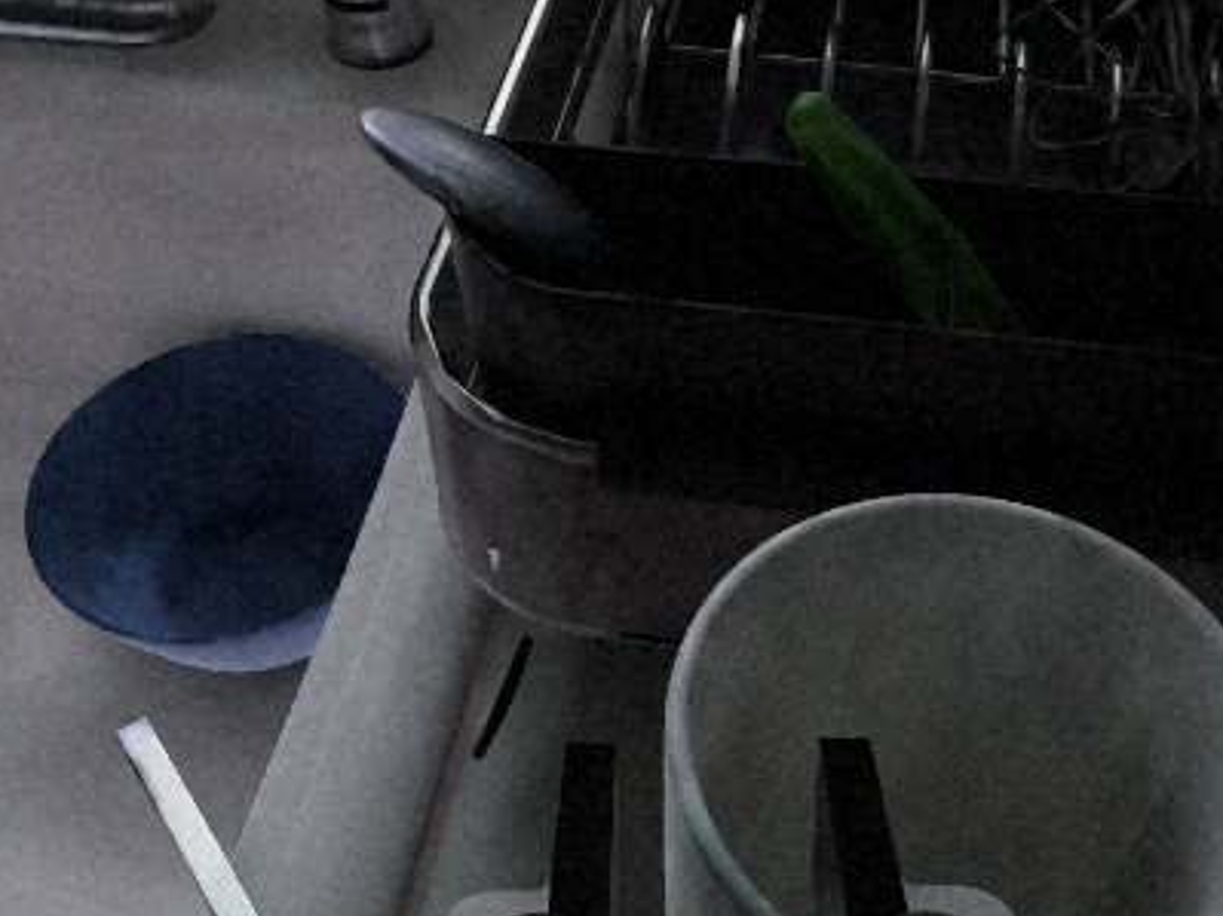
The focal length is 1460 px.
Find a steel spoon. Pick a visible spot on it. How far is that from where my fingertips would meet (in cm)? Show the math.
Where the fingertips would meet: pixel (715, 816), depth ≈ 19.4 cm
Steel spoon: pixel (409, 139), depth ≈ 29.2 cm
Forward = object depth − fingertip depth = 29.2 − 19.4 = 9.8 cm
Right of the fingertips ≈ -5.8 cm
Down from the fingertips ≈ -11.2 cm
Total distance = √(forward² + right² + down²) = √(9.8² + (-5.8)² + (-11.2)²) = 16.0 cm
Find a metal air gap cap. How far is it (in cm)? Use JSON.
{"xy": [363, 7], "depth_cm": 57.7}
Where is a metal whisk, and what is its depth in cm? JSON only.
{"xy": [1178, 133], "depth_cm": 39.3}
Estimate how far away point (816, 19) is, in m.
0.62
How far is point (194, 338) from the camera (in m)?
0.66
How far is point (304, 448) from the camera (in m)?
0.67
